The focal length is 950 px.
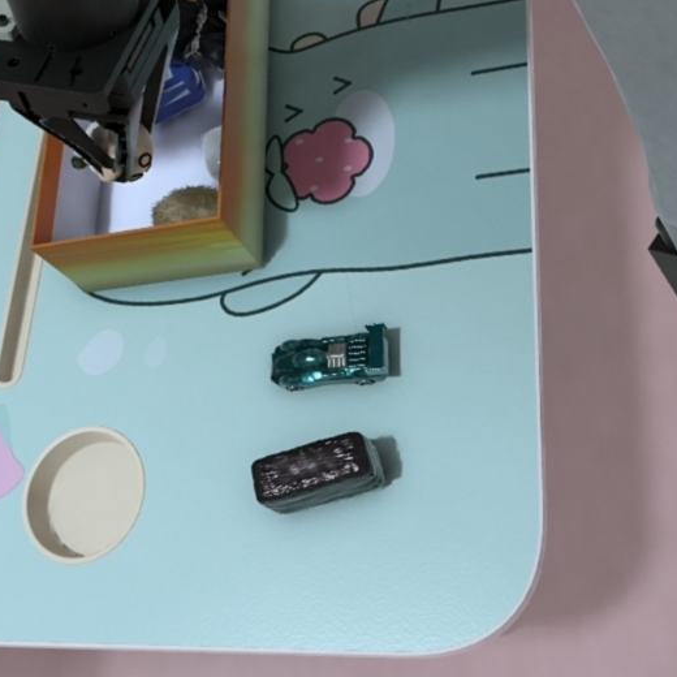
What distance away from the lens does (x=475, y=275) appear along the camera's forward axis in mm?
550

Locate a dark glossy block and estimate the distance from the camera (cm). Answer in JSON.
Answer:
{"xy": [343, 477], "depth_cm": 48.8}

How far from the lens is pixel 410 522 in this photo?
51.0 centimetres

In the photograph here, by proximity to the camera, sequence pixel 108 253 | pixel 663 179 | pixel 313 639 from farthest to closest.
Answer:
pixel 108 253
pixel 313 639
pixel 663 179

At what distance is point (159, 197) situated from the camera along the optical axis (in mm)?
633

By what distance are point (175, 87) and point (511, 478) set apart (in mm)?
339

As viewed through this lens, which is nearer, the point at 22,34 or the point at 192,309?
the point at 22,34

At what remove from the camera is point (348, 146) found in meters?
0.607

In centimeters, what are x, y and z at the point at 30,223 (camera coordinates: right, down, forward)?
(-22.0, -8.2, 66.6)

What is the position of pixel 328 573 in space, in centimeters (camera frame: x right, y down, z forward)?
(-0.5, 12.6, 51.3)

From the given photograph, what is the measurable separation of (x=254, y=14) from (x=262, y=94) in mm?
55

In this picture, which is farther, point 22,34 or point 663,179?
point 22,34

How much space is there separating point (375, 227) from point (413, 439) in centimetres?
13.6

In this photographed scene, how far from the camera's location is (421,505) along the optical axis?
1.679 ft

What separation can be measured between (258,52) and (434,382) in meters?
0.261

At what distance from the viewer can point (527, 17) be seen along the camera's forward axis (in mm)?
602

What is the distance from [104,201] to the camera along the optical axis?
2.117ft

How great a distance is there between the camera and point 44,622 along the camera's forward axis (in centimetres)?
54.9
